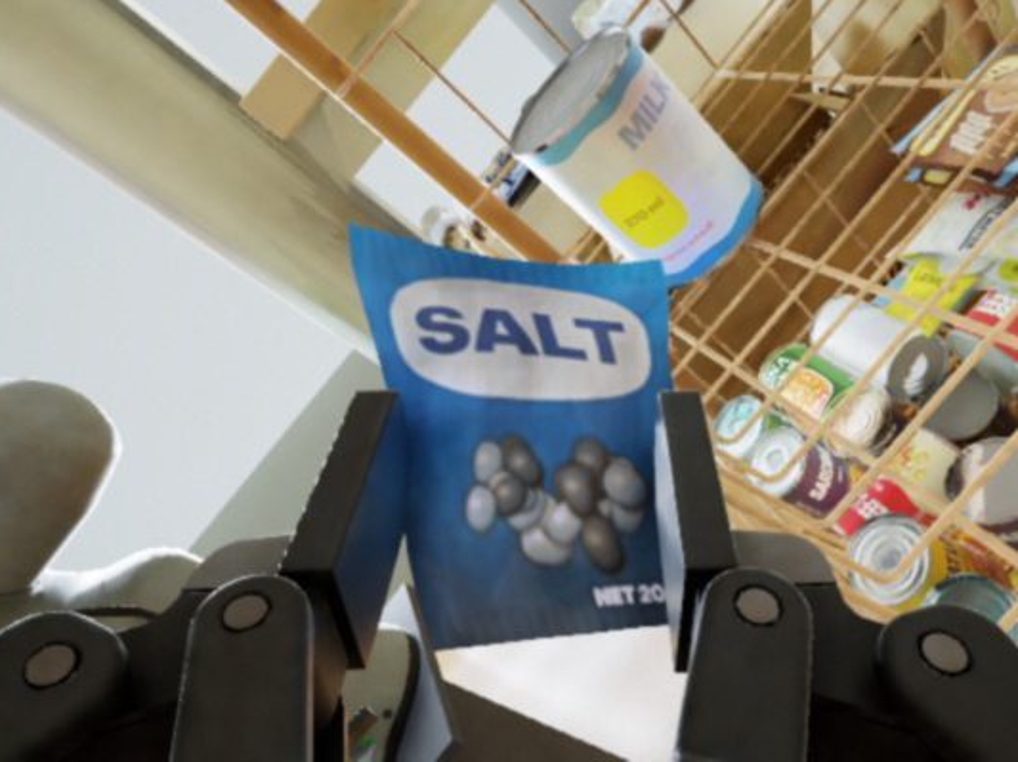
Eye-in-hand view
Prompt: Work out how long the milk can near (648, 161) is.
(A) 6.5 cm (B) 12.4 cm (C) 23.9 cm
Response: B

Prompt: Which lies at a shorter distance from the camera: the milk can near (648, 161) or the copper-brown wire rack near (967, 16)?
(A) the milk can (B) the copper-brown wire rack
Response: A

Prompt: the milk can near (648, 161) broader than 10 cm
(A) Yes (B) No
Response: B

